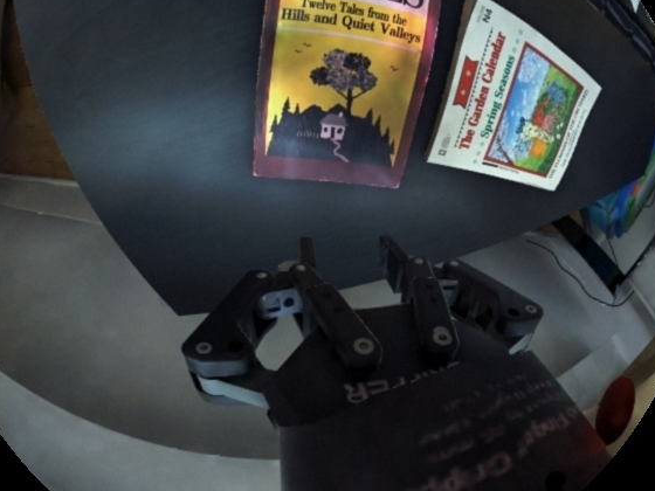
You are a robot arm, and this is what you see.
Tell me the sideways offset of the book at [523, 137] relative to the end effector. [millimetres]
Answer: right 166
Tell me the sideways offset of the spot at pixel [188, 105] relative to the end effector. [millimetres]
Answer: left 104
Tell me the sideways offset of the spot at pixel [110, 108] relative to the end effector. [millimetres]
Answer: left 172
Tell me the sideways offset of the spot at pixel [154, 52] relative to the end effector. [millimetres]
Answer: left 126
How far in front of the end effector tip, along its axis, is the book at [523, 137] (millimetres)?
Answer: 20
